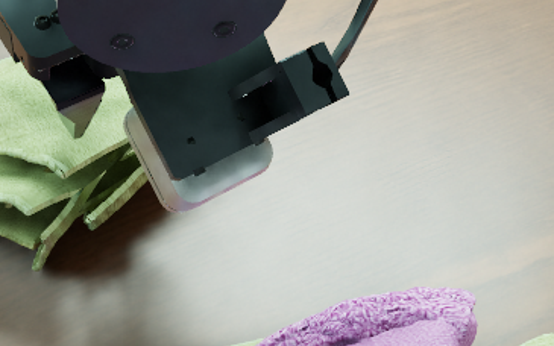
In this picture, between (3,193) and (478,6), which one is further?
(478,6)

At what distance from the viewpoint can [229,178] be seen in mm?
311

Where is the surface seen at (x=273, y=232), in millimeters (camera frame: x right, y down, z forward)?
(-2, 31, 464)

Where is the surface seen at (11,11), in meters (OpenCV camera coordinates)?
(-0.092, -0.056, 0.311)

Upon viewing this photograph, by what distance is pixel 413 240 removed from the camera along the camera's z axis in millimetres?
466

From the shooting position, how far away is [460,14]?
1.932 ft

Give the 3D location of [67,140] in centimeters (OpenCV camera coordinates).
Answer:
(-9.8, -1.5, 41.8)

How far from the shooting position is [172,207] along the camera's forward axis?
31.5 cm

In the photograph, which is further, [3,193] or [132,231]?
[132,231]

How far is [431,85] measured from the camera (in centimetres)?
54.3

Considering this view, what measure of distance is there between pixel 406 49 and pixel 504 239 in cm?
14.9

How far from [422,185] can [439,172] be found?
1.4 centimetres

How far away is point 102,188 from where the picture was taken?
17.73 inches

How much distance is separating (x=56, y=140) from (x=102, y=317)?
0.09 meters

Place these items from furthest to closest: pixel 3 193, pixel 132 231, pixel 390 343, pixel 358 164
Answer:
pixel 358 164 → pixel 132 231 → pixel 3 193 → pixel 390 343

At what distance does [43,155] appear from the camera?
41.0 centimetres

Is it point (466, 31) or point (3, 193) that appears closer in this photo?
point (3, 193)

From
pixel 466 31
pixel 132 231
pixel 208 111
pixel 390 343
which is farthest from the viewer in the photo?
pixel 466 31

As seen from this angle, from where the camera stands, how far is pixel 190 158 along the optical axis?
29.8 centimetres

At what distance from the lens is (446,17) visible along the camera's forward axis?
0.59 metres

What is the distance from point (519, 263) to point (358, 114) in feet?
0.41

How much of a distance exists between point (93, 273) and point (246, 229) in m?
0.08

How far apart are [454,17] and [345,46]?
0.879ft
